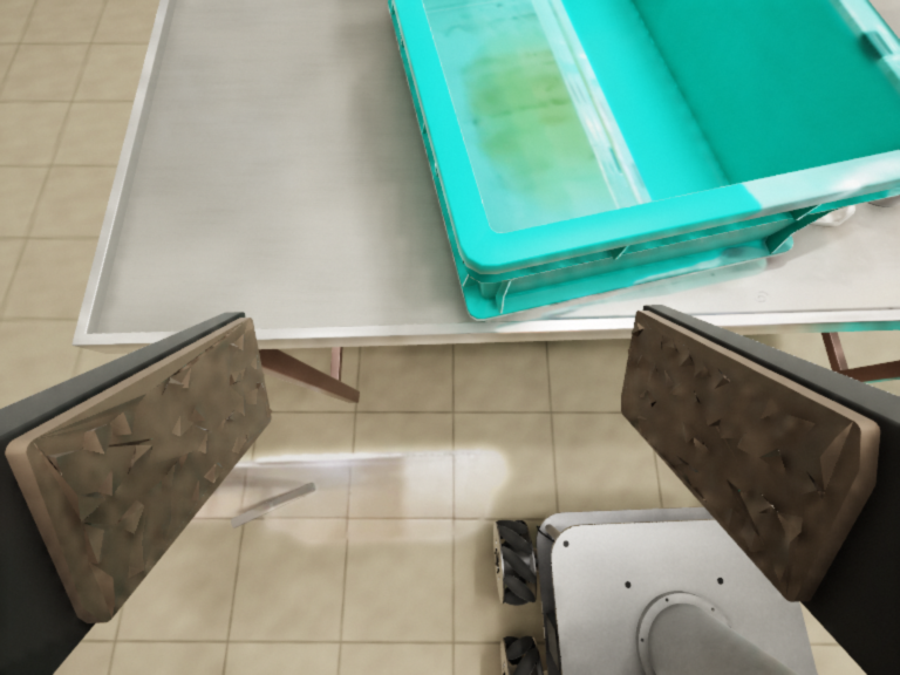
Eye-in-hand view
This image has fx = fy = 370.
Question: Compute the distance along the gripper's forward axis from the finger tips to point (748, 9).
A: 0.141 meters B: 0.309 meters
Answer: B: 0.309 meters

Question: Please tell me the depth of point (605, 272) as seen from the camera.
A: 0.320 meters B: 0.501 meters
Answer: A: 0.320 meters

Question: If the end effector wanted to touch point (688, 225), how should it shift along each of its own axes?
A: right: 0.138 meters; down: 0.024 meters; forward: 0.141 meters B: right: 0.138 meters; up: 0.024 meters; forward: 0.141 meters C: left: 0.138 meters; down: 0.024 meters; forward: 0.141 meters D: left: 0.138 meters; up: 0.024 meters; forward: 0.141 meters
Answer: B: right: 0.138 meters; up: 0.024 meters; forward: 0.141 meters

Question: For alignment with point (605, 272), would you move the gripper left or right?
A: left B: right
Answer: B: right

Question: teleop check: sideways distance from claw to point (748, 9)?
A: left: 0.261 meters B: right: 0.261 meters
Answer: B: right: 0.261 meters

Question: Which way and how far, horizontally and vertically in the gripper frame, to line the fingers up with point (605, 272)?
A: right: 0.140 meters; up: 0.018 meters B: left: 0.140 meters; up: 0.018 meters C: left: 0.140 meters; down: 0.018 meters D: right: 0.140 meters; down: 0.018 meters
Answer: D: right: 0.140 meters; down: 0.018 meters

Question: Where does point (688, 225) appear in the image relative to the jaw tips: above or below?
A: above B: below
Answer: A: above

